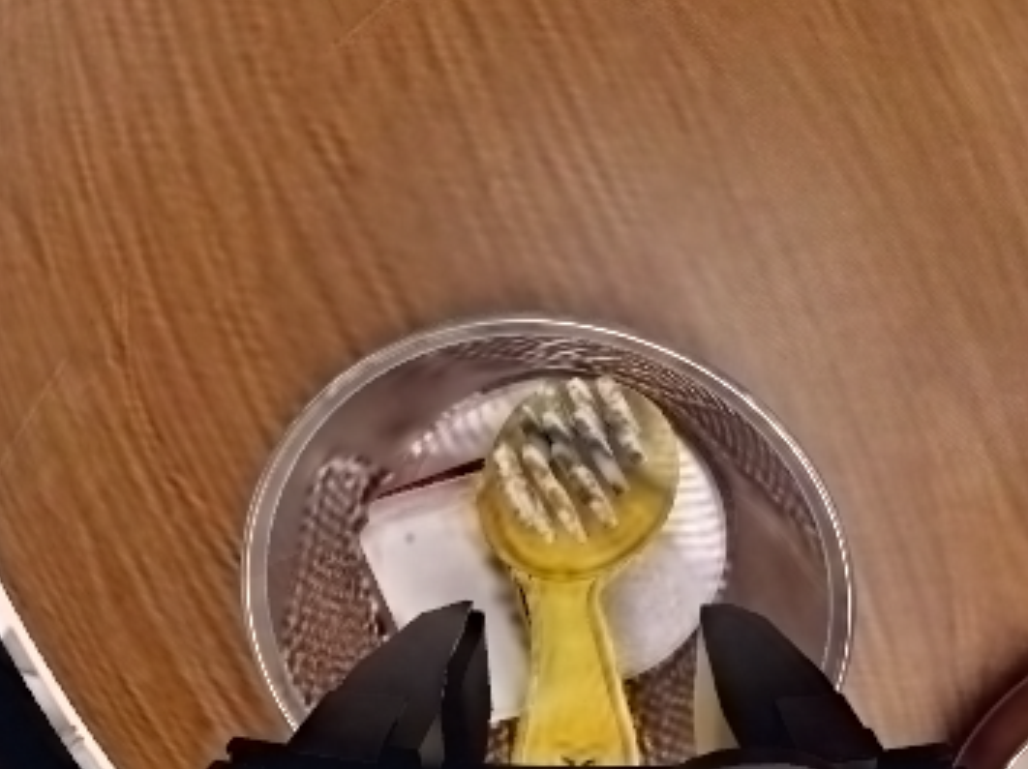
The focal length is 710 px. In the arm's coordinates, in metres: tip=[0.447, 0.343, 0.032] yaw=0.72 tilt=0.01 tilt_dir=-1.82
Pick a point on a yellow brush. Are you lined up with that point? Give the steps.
Yellow brush: pixel (602, 494)
Where the gripper would land: (595, 607)
Offset right in the picture ~ 0.001 m
Offset up in the picture ~ 0.024 m
Picture right, in the arm's axes = (cos(yaw), sin(yaw)) = (cos(0.72), sin(0.72)) = (0.752, 0.659)
Picture up, in the arm's axes = (-sin(yaw), cos(yaw)) = (-0.659, 0.752)
Move = offset right * picture right + offset up * picture up = 0.001 * (0.752, 0.659) + 0.024 * (-0.659, 0.752) = (-0.015, 0.019) m
Goal = tip + move = (0.447, 0.343) + (-0.015, 0.019) = (0.432, 0.362) m
Distance to move = sqrt((-0.015)**2 + 0.019**2) = 0.024 m
Lined up (within 0.02 m)? 0.024 >= 0.02, so no
